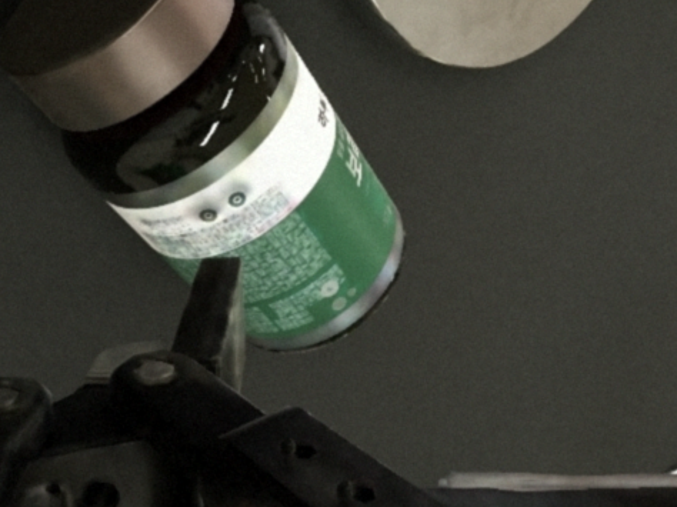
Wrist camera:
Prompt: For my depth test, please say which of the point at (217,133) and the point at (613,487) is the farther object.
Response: point at (217,133)

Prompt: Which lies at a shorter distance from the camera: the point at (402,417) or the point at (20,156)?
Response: point at (20,156)

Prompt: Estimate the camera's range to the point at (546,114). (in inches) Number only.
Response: 14.6

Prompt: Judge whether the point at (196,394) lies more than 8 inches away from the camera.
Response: no

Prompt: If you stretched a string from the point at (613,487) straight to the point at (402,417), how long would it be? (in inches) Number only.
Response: 11.8

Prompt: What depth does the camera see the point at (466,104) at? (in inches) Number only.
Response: 13.4

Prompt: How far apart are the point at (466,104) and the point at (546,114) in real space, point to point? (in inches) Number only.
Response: 2.0

